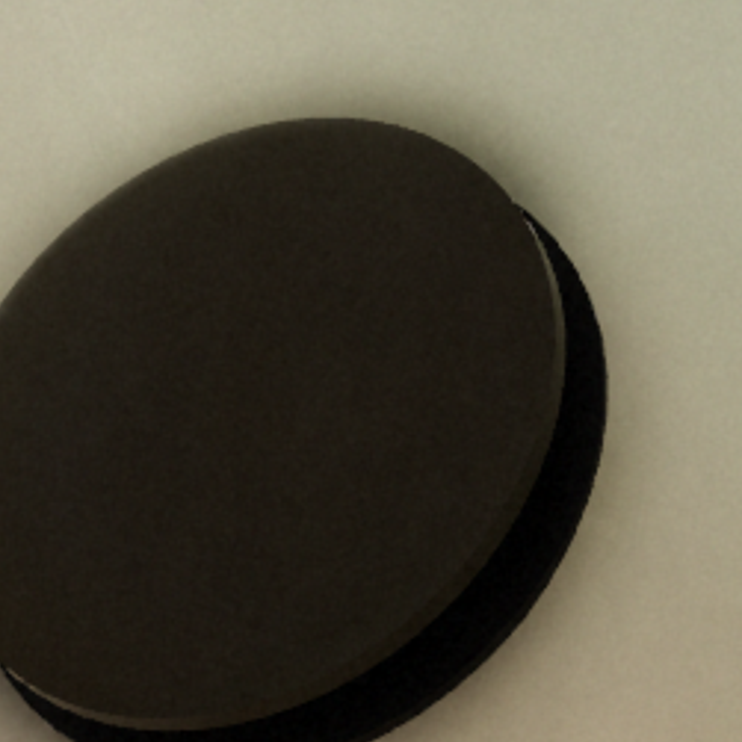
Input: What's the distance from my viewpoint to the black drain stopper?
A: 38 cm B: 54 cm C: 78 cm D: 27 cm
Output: B
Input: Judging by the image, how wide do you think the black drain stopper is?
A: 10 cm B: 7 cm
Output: B
